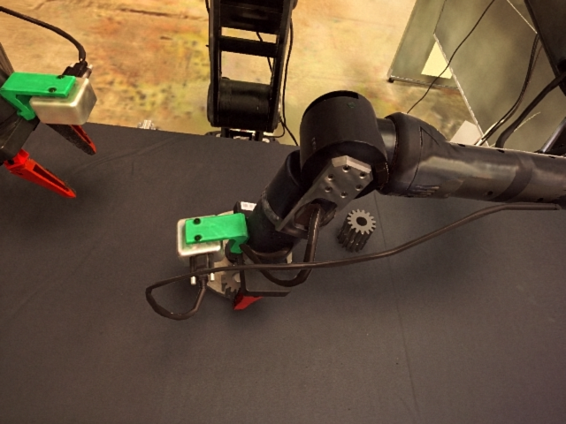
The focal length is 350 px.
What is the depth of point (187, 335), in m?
0.419
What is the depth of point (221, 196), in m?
0.546
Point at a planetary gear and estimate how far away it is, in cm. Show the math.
Location: (354, 227)
Edges: (351, 241), (365, 213)
Apparent span = sqrt((365 - 351)^2 + (241 - 213)^2) = 31 px
Actual span ≈ 4.4 cm
Distance from the camera = focal length * actual span / apparent span = 350 * 4.4 / 31 = 49.7 cm
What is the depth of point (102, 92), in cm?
196.9
